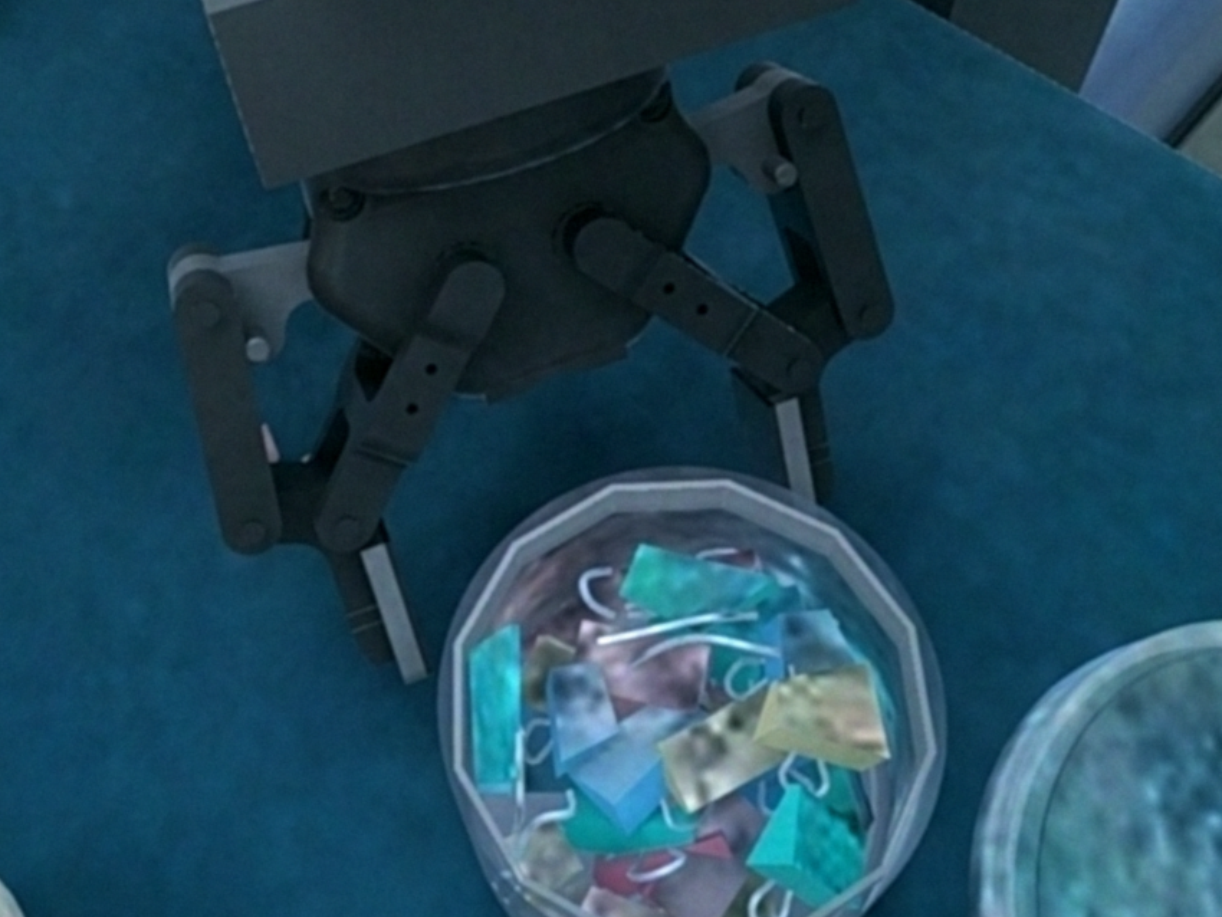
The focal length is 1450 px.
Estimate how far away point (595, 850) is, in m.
0.304
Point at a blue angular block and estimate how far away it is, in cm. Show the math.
Location: (584, 727)
Edges: (550, 668), (576, 761)
Span in the image = √((576 - 550)² + (761 - 668)²) = 97 px
True span ≈ 2.0 cm
Depth = focal length · true span / span in the image = 1450 · 2.0 / 97 = 29.9 cm
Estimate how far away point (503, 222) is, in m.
0.281
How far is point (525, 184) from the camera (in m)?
0.280
